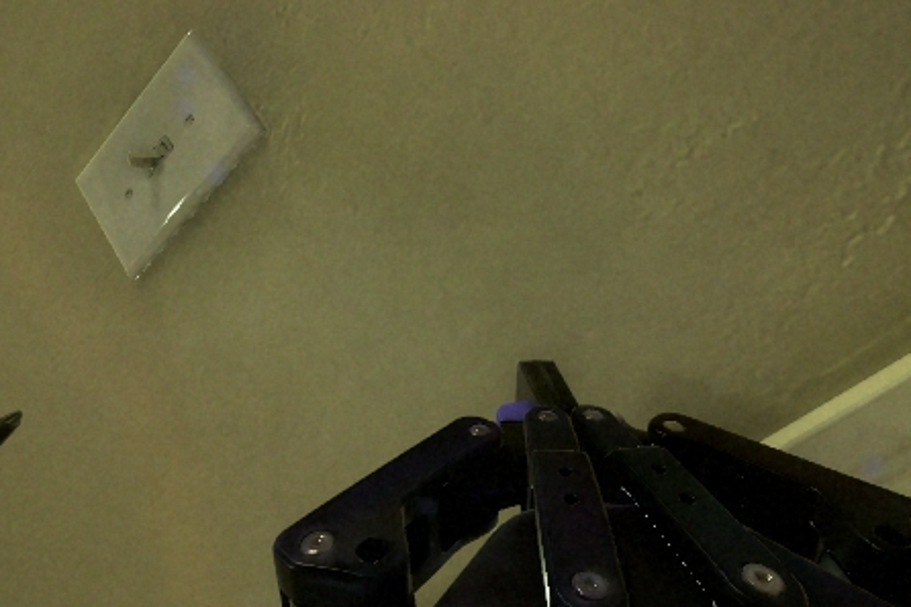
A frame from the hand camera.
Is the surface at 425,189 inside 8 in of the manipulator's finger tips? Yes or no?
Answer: yes
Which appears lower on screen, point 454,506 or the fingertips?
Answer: point 454,506
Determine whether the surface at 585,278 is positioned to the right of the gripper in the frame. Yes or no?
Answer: yes
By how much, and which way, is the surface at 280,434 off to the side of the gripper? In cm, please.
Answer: 11.7 cm to the left
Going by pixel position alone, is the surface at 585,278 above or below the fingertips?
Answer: above
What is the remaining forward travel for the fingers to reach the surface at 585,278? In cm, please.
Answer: approx. 4.3 cm
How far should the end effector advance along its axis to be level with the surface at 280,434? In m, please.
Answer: approx. 0.076 m
